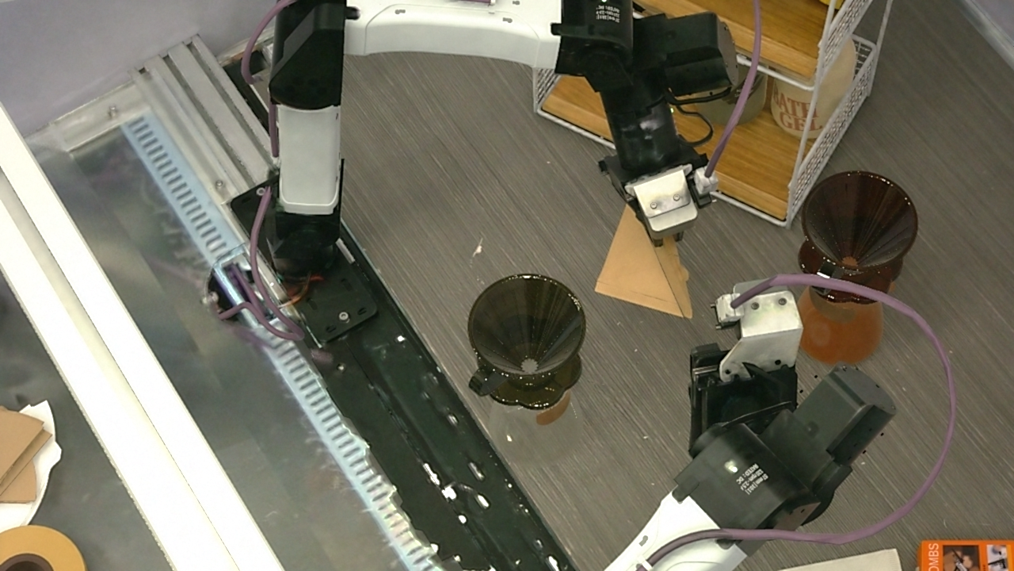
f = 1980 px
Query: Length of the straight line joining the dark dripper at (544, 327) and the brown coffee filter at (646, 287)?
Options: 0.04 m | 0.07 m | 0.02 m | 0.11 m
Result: 0.11 m
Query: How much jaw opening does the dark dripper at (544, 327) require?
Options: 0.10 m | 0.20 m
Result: 0.10 m
